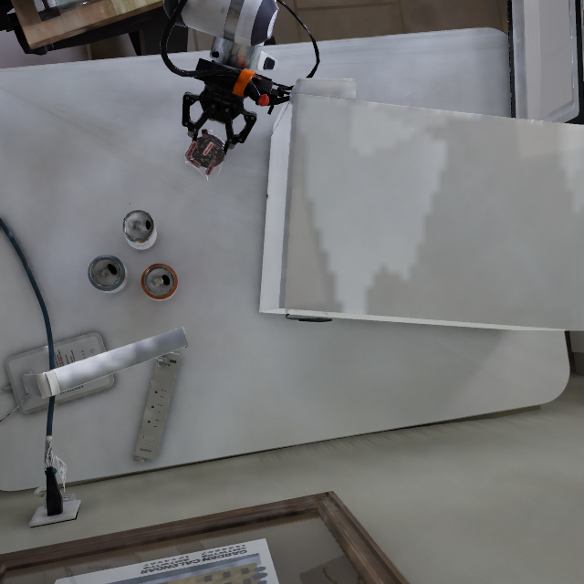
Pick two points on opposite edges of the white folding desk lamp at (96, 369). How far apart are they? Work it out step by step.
Physical size ≈ 10.8 cm
Opposite edges: (85, 335), (102, 389)
Size in the image = sqrt((102 - 85)^2 + (389 - 335)^2) = 57 px
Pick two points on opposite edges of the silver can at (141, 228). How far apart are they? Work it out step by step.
Physical size ≈ 5.9 cm
Opposite edges: (125, 237), (154, 222)
Size in the image = sqrt((154 - 125)^2 + (237 - 222)^2) = 33 px
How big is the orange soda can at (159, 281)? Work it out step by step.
Physical size ≈ 6.9 cm
Opposite edges: (159, 262), (159, 300)
Size in the image = 300 - 262 = 38 px
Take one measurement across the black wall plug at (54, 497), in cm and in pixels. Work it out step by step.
Physical size ≈ 6.4 cm
Opposite edges: (54, 474), (54, 515)
Size in the image = 515 - 474 = 41 px
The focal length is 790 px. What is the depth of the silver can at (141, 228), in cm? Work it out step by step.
Depth = focal length * physical size / size in the image = 790 * 5.9 / 33 = 141.2 cm
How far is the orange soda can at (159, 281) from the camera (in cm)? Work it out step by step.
Depth = focal length * physical size / size in the image = 790 * 6.9 / 38 = 143.4 cm
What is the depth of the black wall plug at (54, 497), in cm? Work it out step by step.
Depth = focal length * physical size / size in the image = 790 * 6.4 / 41 = 123.3 cm
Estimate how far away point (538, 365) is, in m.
1.645
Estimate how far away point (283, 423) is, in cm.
155.9
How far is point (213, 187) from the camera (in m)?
1.556
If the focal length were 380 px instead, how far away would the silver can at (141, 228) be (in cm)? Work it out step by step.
Depth = focal length * physical size / size in the image = 380 * 5.9 / 33 = 67.9 cm
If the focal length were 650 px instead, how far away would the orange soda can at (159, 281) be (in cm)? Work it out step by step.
Depth = focal length * physical size / size in the image = 650 * 6.9 / 38 = 118.0 cm
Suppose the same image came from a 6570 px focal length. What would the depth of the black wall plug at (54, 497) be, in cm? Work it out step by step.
Depth = focal length * physical size / size in the image = 6570 * 6.4 / 41 = 1025.6 cm
